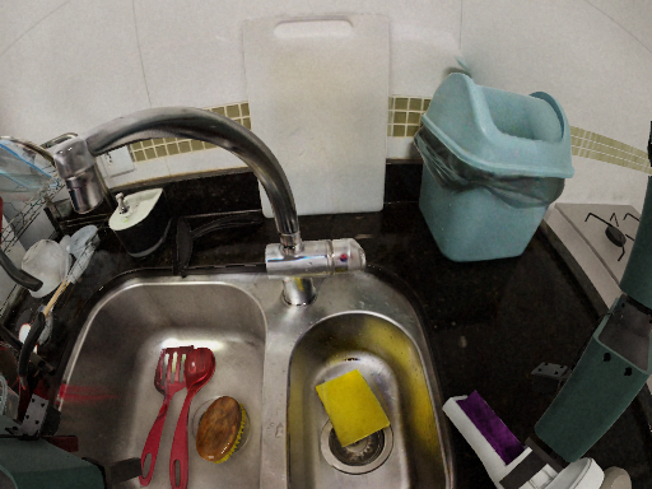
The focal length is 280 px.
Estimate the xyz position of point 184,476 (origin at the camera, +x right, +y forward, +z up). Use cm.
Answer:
(-24.0, 31.7, -39.3)

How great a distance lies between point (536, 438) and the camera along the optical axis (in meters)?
0.12

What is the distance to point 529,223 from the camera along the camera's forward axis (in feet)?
1.24

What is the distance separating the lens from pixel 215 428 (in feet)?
1.27

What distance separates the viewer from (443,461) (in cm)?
23.4

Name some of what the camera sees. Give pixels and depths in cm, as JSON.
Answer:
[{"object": "silver tap spout", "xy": [159, 122], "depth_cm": 15.6}, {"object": "blue bin", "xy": [479, 231], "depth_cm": 38.3}, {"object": "white cutting board", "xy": [292, 83], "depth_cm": 40.4}]

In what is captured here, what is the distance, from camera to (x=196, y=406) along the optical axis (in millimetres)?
445

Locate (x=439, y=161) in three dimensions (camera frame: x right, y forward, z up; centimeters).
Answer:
(16.4, 37.1, 12.0)

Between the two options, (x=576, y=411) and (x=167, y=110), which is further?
(x=167, y=110)

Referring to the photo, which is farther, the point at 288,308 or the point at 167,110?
the point at 288,308

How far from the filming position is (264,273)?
46.1 cm

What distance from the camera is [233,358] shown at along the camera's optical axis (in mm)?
515

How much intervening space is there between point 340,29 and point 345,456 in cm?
68.2

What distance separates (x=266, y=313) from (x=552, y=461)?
1.254 ft

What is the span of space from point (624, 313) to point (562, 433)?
0.09m

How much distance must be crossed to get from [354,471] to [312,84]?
2.019 feet

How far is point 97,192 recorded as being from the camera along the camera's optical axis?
137mm

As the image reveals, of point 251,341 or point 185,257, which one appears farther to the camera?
point 251,341
